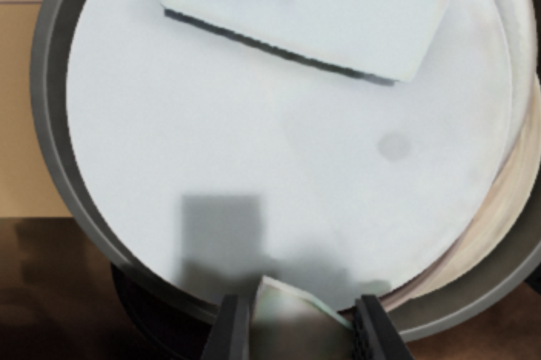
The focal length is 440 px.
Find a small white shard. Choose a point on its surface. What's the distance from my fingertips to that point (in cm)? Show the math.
Where the fingertips would meet: pixel (300, 330), depth: about 13.1 cm
Small white shard: pixel (288, 334), depth: about 12.7 cm
Ahead = object depth - fingertip depth = 12.7 - 13.1 = -0.4 cm
Right of the fingertips: about -0.4 cm
Down from the fingertips: about 0.0 cm
Straight-line distance = sqrt(ahead^2 + right^2 + down^2) = sqrt((-0.4)^2 + (-0.4)^2 + 0.0^2) = 0.6 cm
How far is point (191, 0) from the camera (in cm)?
12.4
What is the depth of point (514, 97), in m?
0.155
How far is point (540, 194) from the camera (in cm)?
18.4
